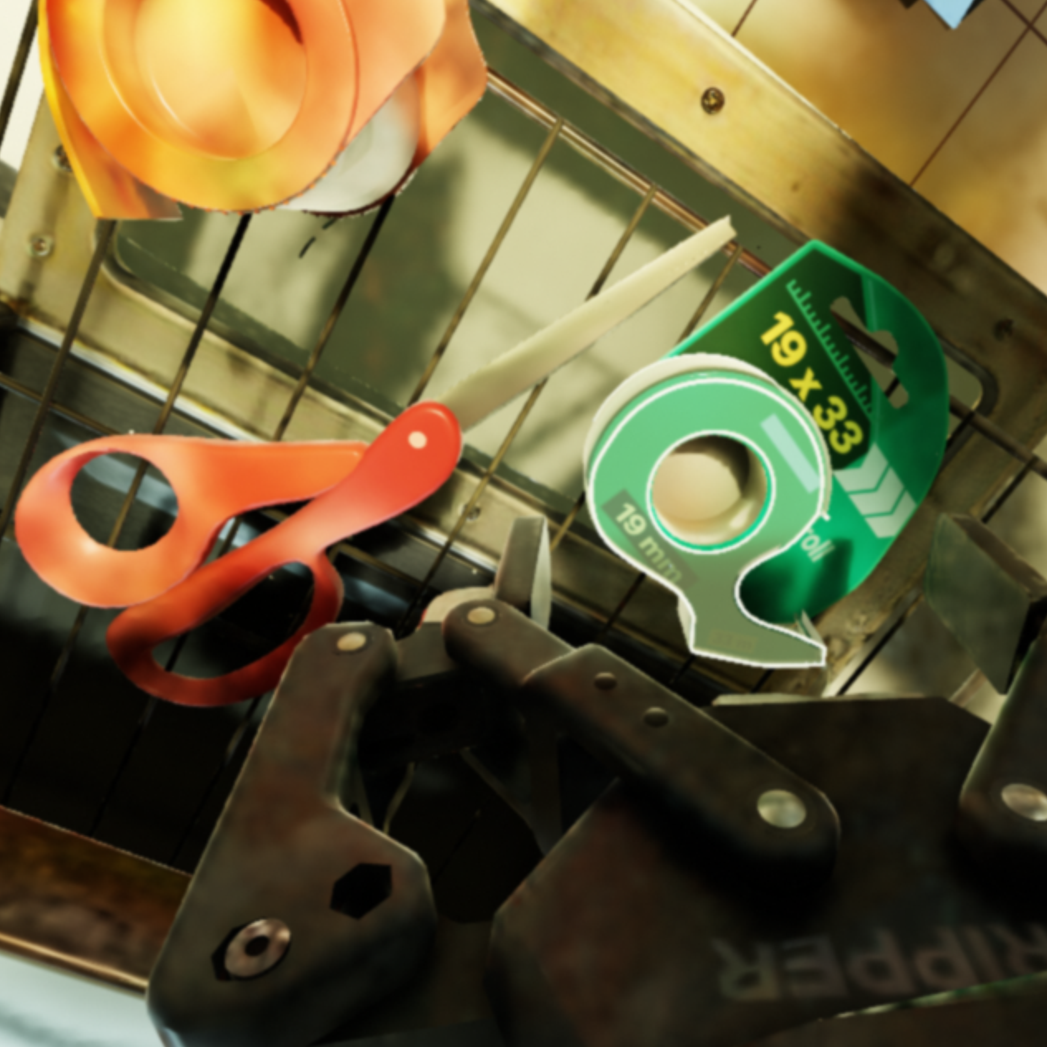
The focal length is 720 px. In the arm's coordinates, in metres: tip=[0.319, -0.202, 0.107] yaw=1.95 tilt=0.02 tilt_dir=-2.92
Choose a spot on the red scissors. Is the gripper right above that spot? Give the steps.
Red scissors: at (406, 458)
Going straight down, the gripper lands at: (707, 478)
Gap right in the picture ~ -0.081 m
Gap up in the picture ~ 0.008 m
Picture right, in the arm's axes = (cos(yaw), sin(yaw)) = (cos(1.95), sin(1.95)) = (-0.370, 0.929)
Picture up, in the arm's axes = (-sin(yaw), cos(yaw)) = (-0.929, -0.370)
Move = gap right * picture right + gap up * picture up = -0.081 * (-0.370, 0.929) + 0.008 * (-0.929, -0.370) = (0.023, -0.078) m
Target = tip + move = (0.319, -0.202) + (0.023, -0.078) = (0.342, -0.280) m
Length of the move = sqrt(0.023**2 + (-0.078)**2) = 0.081 m
Lined up (within 0.02 m)? 0.081 >= 0.02, so no
